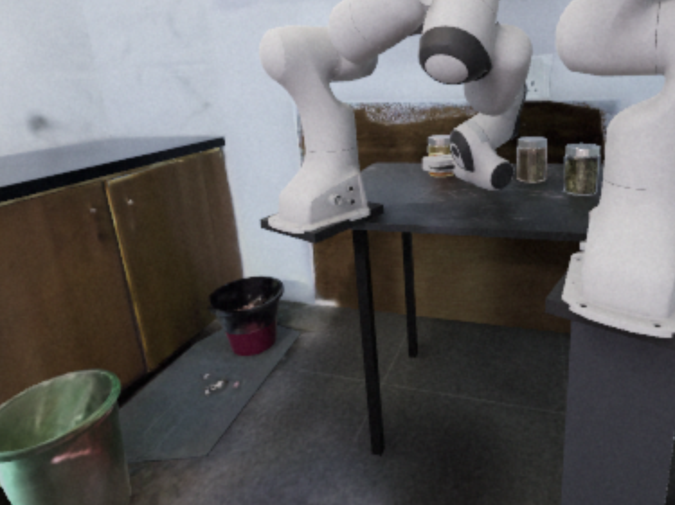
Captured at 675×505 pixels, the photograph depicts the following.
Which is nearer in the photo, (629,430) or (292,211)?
(629,430)

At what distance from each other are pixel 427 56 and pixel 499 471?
3.558 feet

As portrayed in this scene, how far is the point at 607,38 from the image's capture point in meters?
0.407

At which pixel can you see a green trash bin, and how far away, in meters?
(67, 477), 1.152 meters

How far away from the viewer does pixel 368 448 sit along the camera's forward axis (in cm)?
131.2

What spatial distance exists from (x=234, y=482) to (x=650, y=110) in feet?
4.302

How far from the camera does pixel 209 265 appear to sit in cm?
200.3

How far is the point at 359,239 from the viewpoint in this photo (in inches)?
40.30

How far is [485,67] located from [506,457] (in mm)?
1062

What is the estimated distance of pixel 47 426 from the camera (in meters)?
1.317

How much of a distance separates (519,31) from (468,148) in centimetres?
33.6

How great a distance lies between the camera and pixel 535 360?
4.883ft

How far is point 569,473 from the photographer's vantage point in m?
0.676

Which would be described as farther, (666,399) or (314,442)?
(314,442)

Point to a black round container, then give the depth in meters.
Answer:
[249, 304], 1.849 meters

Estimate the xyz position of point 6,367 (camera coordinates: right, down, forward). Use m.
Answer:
(-0.823, 0.268, 1.402)

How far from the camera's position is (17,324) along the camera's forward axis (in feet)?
4.598

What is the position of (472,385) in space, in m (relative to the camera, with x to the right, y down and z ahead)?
(0.499, 0.426, 1.443)

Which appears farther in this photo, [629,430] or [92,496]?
[92,496]
